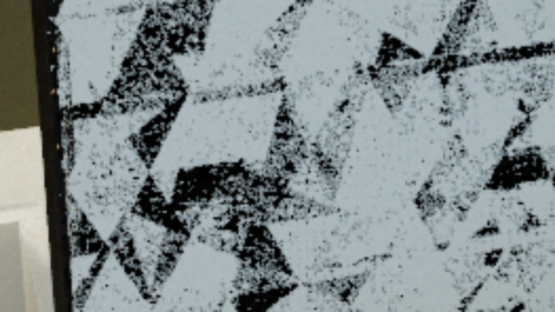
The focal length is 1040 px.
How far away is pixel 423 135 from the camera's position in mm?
399

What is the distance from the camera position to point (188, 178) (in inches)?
15.77

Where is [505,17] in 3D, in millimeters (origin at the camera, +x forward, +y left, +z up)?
(385, -82, 50)

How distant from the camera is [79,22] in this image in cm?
32.6

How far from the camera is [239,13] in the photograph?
0.34 meters

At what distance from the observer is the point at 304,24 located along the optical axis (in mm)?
356

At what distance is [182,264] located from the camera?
0.39 metres

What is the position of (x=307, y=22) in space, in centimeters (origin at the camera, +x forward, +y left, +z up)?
(35.6, -1.0, 4.6)

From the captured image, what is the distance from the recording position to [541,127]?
1.368ft

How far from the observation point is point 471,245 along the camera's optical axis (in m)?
0.44

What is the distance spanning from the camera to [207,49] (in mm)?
348
